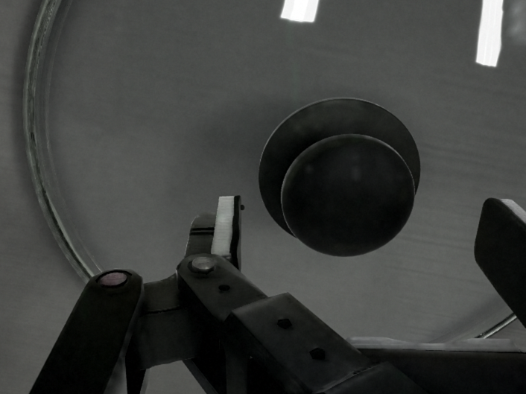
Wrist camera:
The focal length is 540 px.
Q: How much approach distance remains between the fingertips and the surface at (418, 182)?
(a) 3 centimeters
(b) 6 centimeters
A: (a) 3 centimeters
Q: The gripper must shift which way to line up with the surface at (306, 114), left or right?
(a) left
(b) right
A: (a) left
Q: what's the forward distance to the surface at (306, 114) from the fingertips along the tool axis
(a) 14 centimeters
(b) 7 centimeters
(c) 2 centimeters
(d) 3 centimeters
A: (d) 3 centimeters
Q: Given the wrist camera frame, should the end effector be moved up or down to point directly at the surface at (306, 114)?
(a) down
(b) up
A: (b) up
